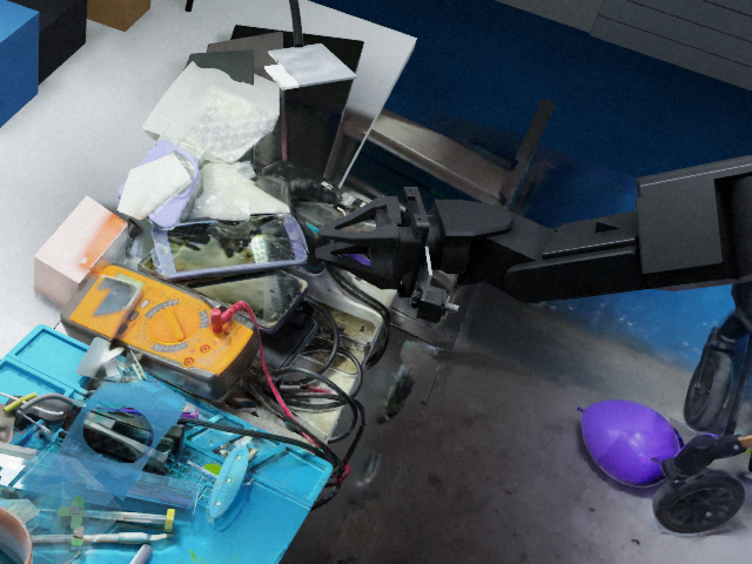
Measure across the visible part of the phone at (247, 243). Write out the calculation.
Real size ≈ 14.3 cm
Endpoints: (157, 254), (299, 238)
Size in the image = √((299 - 157)² + (254 - 238)²) = 143 px
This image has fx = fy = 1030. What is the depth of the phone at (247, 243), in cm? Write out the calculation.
Depth = focal length · real size / size in the image = 1030 · 14.3 / 143 = 103.0 cm
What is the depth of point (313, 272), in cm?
113.8
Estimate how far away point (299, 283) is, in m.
1.016
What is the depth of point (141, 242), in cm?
108.6
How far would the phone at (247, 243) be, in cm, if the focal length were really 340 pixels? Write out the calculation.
Depth = focal length · real size / size in the image = 340 · 14.3 / 143 = 34.0 cm
